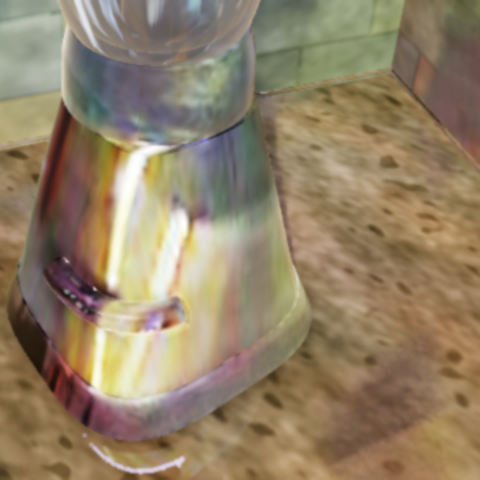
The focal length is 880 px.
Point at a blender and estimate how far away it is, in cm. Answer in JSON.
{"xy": [146, 188], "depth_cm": 33.4}
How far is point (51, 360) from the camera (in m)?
0.397
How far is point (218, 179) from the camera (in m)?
0.348
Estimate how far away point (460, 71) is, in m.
0.534
